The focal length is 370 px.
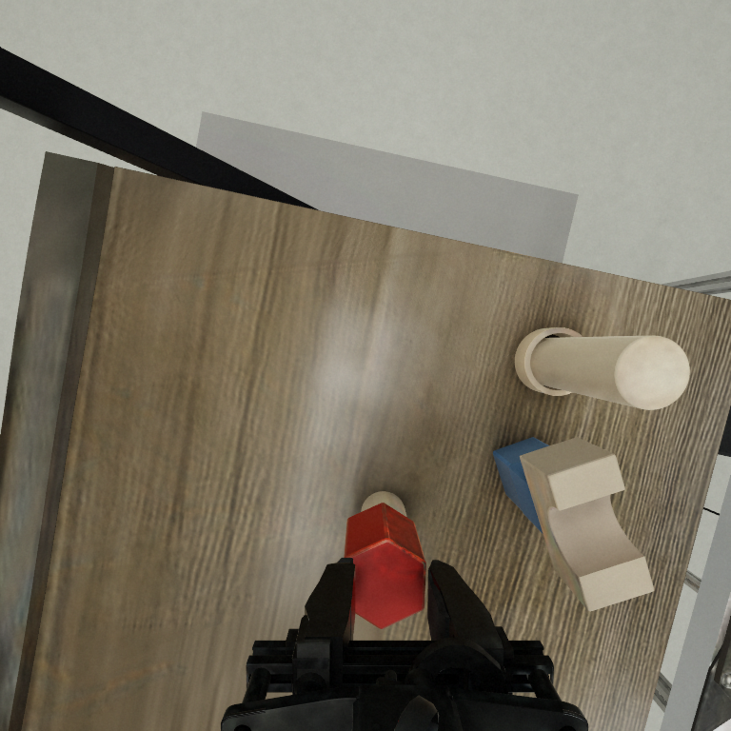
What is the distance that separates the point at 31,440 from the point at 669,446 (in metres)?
0.41

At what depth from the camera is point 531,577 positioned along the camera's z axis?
0.805 feet

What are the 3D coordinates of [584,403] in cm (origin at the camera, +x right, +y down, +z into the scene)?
(14.0, 2.4, 23.8)

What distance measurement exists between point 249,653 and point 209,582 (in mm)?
54

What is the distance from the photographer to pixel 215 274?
23.1cm

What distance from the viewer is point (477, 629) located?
0.413 feet

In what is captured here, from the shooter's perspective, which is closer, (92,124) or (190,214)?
(92,124)

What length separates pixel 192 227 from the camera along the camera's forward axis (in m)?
0.23

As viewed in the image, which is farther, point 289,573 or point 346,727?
point 289,573

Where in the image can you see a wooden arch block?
(579, 557)

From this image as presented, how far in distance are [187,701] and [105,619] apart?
3.06 inches

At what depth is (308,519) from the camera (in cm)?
24.1

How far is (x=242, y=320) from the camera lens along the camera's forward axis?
233 mm

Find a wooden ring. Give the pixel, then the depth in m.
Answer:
[523,364], 0.223 m

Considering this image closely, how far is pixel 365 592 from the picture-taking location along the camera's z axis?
0.564ft

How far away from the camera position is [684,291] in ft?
0.77

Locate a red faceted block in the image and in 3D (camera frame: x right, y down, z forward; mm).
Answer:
(374,542), at (4, 81, 172)

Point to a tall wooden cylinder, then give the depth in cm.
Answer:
[552, 363], 19.6 cm

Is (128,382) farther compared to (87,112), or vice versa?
(128,382)

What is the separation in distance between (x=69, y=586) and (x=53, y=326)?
0.17m

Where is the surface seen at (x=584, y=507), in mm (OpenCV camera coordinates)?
(98, 64, 168)
